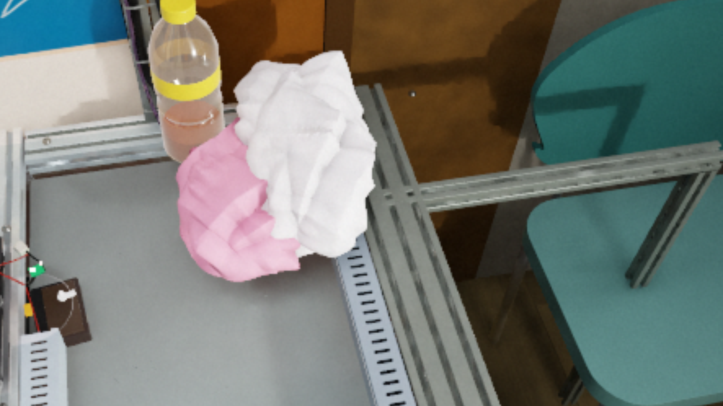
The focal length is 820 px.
Say which is nearer to the lens: point (x=425, y=322) or point (x=416, y=126). Use a full sentence. Answer: Point (x=425, y=322) and point (x=416, y=126) differ in depth, and the closer of them is point (x=425, y=322).
Which is farther from the spot the photo was taken from, point (x=371, y=69) or the pink cloth @ (x=219, y=248)? Use a full sentence. Answer: Between point (x=371, y=69) and the pink cloth @ (x=219, y=248), the greater distance from the camera belongs to point (x=371, y=69).
Camera-to-bottle @ (x=180, y=39) range? A rough figure will do. Use a full sentence. Answer: The bottle @ (x=180, y=39) has a depth from the camera of 0.94 m.
Does point (x=289, y=258) appear deeper in the image than point (x=640, y=263)? Answer: No.
What is the depth value of point (x=469, y=349)? A rough figure will do. Tell me briefly. Answer: The depth of point (x=469, y=349) is 0.96 m.
Could you estimate how far point (x=397, y=227) is from the camera? A rough figure will do. Tell me briefly. Answer: The camera's distance to point (x=397, y=227) comes out to 1.07 m.
Give the 3D distance separating point (x=640, y=263) and the pink cloth @ (x=219, y=248). A rough figure will do. Use a full sentence. Answer: The 3D distance between point (x=640, y=263) and the pink cloth @ (x=219, y=248) comes to 0.77 m.
distance point (x=289, y=258) and point (x=397, y=227)
A rough figure will do. Tell me briefly. Answer: Between point (x=289, y=258) and point (x=397, y=227), the distance is 0.16 m.
